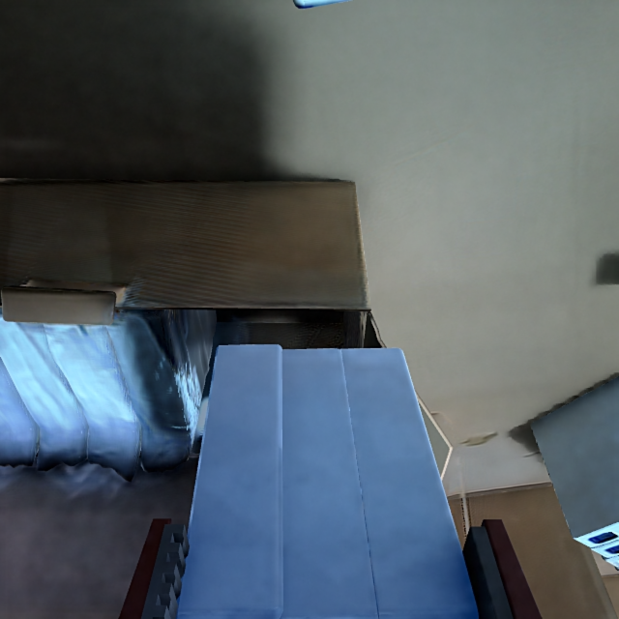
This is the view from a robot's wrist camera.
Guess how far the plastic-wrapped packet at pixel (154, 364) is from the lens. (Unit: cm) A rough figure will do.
around 20 cm
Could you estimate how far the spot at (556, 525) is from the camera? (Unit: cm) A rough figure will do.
around 41 cm
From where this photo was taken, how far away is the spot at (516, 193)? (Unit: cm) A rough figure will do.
around 26 cm
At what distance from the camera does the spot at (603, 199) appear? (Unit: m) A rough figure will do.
around 0.26 m
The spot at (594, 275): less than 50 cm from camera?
yes
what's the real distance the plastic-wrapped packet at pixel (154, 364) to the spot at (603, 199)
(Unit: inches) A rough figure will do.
around 9 in
